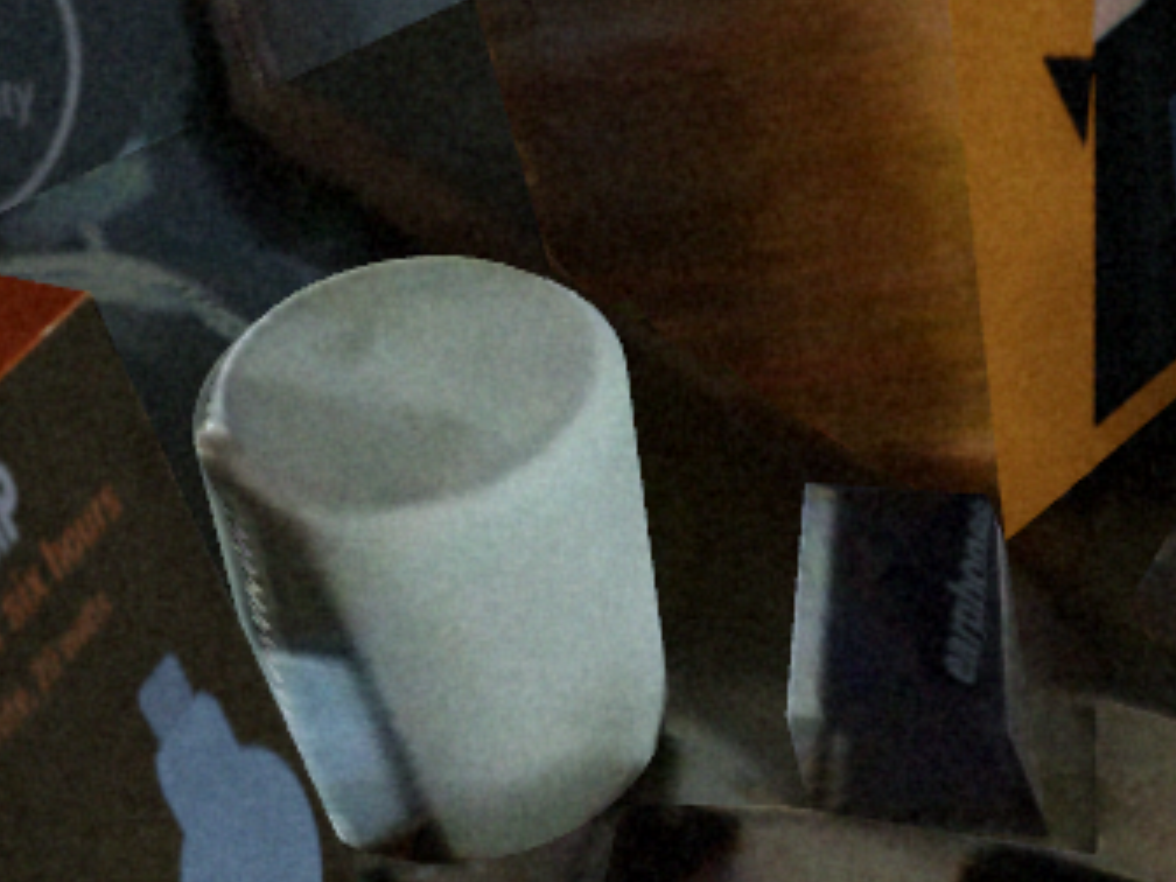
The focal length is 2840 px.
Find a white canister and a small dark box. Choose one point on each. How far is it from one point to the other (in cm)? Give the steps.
White canister: at (463, 614), depth ≈ 56.8 cm
Small dark box: at (932, 722), depth ≈ 60.4 cm
Difference in the image plane ≈ 9.9 cm
Depth difference = 60.4 - 56.8 = 3.6 cm
Total distance = sqrt(difference in the image plane^2 + depth difference^2) = sqrt(9.9^2 + 3.6^2) = 10.5 cm
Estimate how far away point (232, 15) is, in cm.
85.0
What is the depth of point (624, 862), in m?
0.606
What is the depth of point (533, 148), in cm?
75.5
